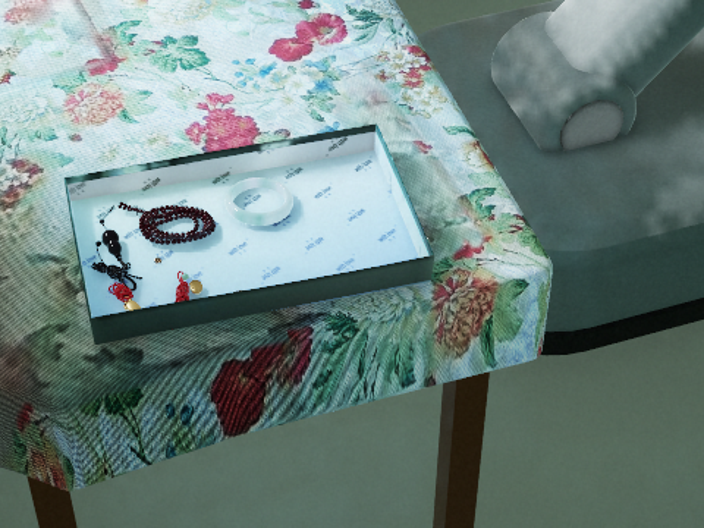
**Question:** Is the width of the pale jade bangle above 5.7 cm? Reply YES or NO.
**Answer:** YES

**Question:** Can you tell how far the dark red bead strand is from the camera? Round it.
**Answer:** 155 cm

